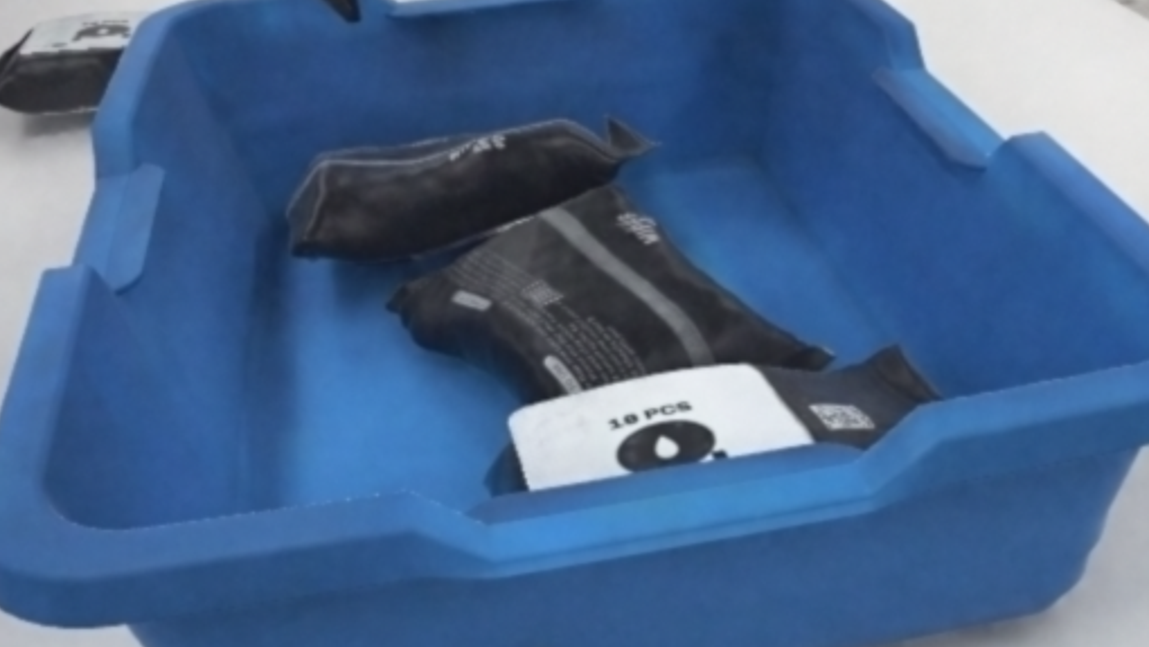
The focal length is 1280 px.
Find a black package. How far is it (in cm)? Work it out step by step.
Pixel: (361, 188)
Endpoints: (286, 218), (619, 171)
Apparent span = √((619 - 286)² + (218 - 171)²) = 336 px
Actual span ≈ 10.7 cm
Distance = focal length · actual span / apparent span = 1280 · 10.7 / 336 = 40.8 cm
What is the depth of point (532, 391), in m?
0.34
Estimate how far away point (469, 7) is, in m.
0.45
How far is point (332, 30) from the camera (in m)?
0.45
